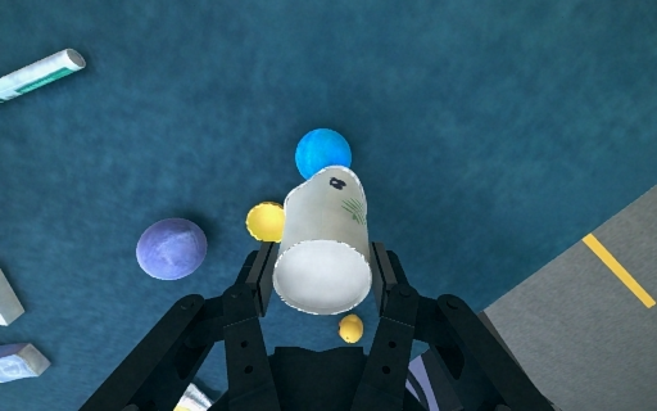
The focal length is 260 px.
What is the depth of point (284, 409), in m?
0.073
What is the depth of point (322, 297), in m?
0.148
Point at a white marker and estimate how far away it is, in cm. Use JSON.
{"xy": [30, 82], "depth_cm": 21.7}
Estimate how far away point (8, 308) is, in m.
0.328
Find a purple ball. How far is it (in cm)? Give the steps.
Position in the image: (185, 240)
Edges: (171, 218), (171, 279)
Size in pixels = 279 − 218 = 61 px
Actual size ≈ 6.0 cm
Depth = focal length × actual size / size in pixels = 260 × 6.0 / 61 = 25.6 cm
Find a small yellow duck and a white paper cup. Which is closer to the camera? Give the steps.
Small yellow duck: pixel (350, 330), depth ≈ 33.0 cm
White paper cup: pixel (306, 274), depth ≈ 14.0 cm
Depths: 14.0 < 33.0
Closer to the camera: white paper cup
